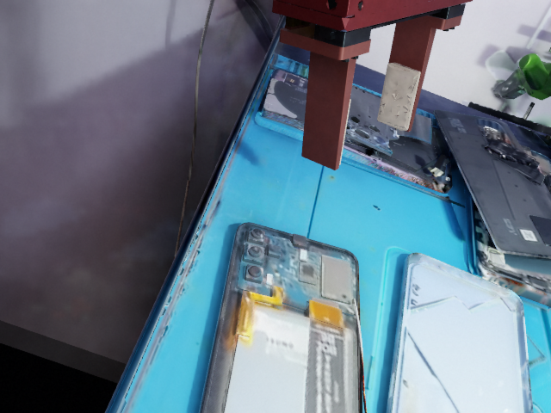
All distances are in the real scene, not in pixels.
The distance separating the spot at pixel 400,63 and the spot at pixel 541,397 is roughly 20.9 cm.
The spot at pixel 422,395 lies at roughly 29.0 cm from the camera.
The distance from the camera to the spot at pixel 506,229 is 37.4 cm.
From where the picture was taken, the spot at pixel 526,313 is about 35.9 cm away.
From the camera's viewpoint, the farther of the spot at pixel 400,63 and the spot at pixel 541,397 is the spot at pixel 400,63.
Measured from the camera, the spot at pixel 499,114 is 57.7 cm away.
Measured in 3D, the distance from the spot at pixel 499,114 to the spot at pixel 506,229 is 24.0 cm.
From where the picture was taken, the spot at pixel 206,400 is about 24.8 cm away.
